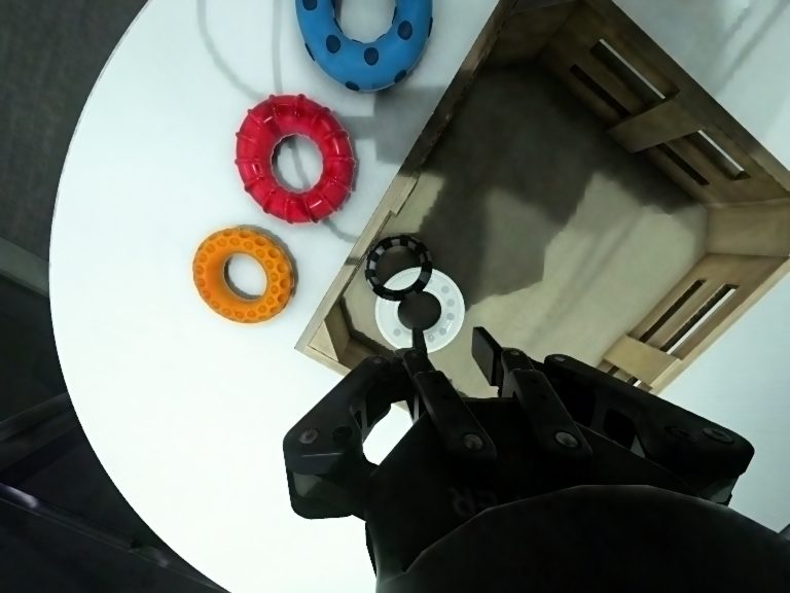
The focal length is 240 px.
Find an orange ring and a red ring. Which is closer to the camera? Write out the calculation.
Orange ring: at (229, 306), depth: about 22.2 cm
Red ring: at (336, 173), depth: about 19.0 cm
Compare the depths: 19.0 < 22.2
Closer to the camera: red ring
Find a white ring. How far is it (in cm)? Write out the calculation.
Position in the image: (443, 326)
Edge pixels: (443, 274), (443, 346)
Apparent size = 346 - 274 = 72 px
Real size: about 6.9 cm
Distance = focal length * real size / apparent size = 240 * 6.9 / 72 = 23.0 cm
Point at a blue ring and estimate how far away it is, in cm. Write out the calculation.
Position in the image: (364, 64)
Edge pixels: (305, 45), (424, 45)
Apparent size = 424 - 305 = 119 px
Real size: about 8.6 cm
Distance = focal length * real size / apparent size = 240 * 8.6 / 119 = 17.3 cm
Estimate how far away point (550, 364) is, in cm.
11.4
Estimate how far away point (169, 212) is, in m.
0.22
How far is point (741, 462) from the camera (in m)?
0.07
